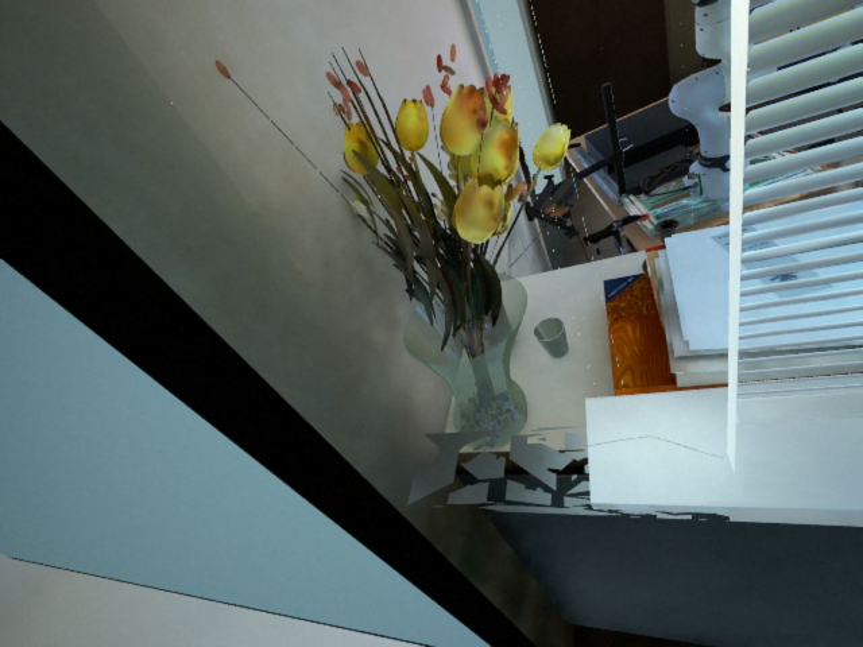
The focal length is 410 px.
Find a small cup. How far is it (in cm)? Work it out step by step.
Position in the image: (550, 329)
Opposite edges: (541, 320), (567, 351)
Apparent span = √((567 − 541)² + (351 − 320)²) = 40 px
Physical span ≈ 7.1 cm
Distance from the camera = focal length × physical span ÷ apparent span = 410 × 7.1 ÷ 40 = 72.8 cm
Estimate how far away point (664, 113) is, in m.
1.80
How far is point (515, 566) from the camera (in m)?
0.94
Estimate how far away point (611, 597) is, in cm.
100.9
